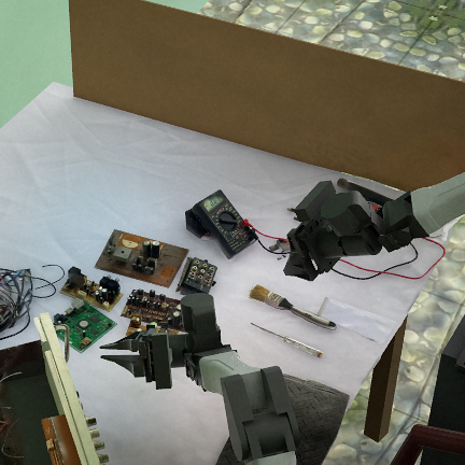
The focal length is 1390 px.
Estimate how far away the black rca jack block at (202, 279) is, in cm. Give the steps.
Physical size ≈ 6.7 cm
Edge pixels: (182, 273), (215, 284)
Apparent size = √((215 − 182)² + (284 − 273)²) = 35 px
Distance = focal length × physical size ÷ apparent size = 1390 × 6.7 ÷ 35 = 266.1 cm
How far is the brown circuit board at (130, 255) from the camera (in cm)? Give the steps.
Physical size ≈ 15.8 cm
Edge pixels: (104, 248), (179, 269)
Apparent size = √((179 − 104)² + (269 − 248)²) = 78 px
Distance = focal length × physical size ÷ apparent size = 1390 × 15.8 ÷ 78 = 281.6 cm
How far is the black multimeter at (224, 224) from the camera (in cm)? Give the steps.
Physical size ≈ 12.5 cm
Edge pixels: (205, 198), (243, 249)
Apparent size = √((243 − 205)² + (249 − 198)²) = 64 px
Distance = focal length × physical size ÷ apparent size = 1390 × 12.5 ÷ 64 = 271.5 cm
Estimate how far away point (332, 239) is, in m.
2.416
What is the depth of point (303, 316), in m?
2.596
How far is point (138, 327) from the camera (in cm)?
259.8
